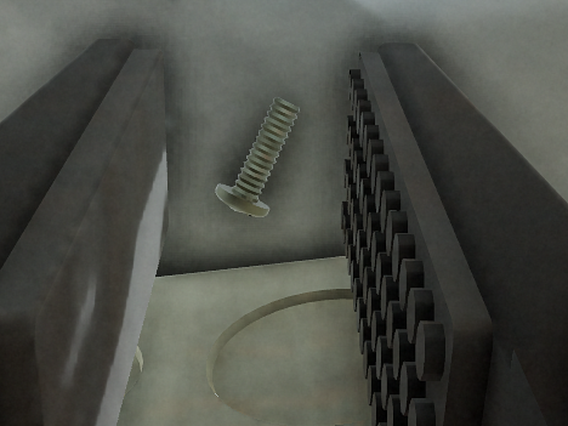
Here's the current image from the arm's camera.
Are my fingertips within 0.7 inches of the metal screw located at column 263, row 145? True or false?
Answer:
true
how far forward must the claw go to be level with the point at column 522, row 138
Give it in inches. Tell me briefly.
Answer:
Roughly 0.4 inches.
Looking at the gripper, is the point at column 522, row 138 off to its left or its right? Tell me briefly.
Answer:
Right, as far as I can tell.
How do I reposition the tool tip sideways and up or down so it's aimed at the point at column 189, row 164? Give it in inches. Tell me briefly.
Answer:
About 0.3 inches to the left and 0.2 inches down.
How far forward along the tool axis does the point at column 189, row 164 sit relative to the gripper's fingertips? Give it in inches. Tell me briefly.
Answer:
0.4 inches from the fingertips.
